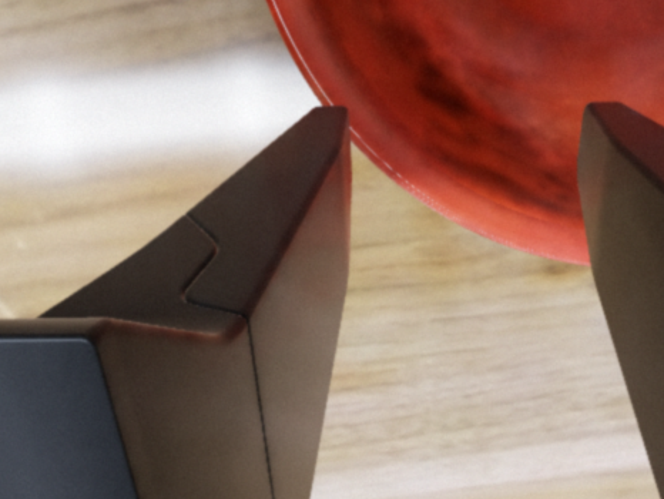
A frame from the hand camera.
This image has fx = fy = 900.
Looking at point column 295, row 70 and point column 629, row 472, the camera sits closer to point column 295, row 70.
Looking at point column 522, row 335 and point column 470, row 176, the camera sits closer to point column 470, row 176.
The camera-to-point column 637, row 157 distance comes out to 0.089 metres.
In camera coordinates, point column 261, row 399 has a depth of 0.070 metres.
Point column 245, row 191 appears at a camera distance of 0.085 metres.
